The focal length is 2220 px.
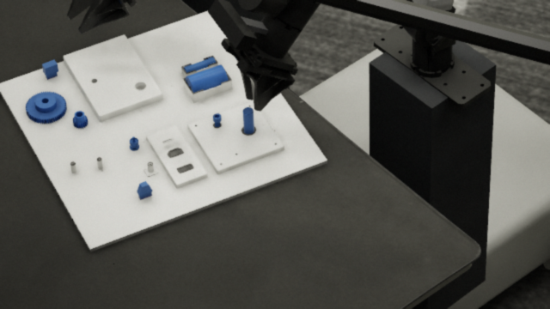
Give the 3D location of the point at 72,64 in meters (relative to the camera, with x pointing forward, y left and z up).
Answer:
(3.458, 0.315, 0.140)

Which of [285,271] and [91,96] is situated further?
[91,96]

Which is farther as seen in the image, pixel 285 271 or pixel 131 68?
pixel 131 68

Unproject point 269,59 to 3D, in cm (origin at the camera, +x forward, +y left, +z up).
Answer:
(321.7, 0.8, 13.8)

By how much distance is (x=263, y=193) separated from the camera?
3.28 metres

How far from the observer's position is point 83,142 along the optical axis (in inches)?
132.29

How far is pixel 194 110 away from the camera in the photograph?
3399mm

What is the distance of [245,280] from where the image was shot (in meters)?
3.17

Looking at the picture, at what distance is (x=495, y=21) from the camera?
4607mm

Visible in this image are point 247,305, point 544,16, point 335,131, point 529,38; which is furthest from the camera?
point 544,16

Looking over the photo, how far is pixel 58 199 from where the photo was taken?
3289 mm

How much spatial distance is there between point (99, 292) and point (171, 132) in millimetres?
315

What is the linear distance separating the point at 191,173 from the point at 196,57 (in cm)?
25.9

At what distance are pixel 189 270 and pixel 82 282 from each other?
0.15 metres

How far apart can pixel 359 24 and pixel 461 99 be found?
48.59 inches

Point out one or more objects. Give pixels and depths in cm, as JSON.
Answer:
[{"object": "blue peg", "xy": [249, 113], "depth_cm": 332.0}, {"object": "large blue gear", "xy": [48, 111], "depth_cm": 339.1}, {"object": "thin blue rod", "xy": [209, 62], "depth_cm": 345.1}, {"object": "thick blue cylinder", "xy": [196, 79], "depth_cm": 339.9}]

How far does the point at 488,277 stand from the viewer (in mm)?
3944

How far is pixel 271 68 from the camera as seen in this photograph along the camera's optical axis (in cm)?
325.2
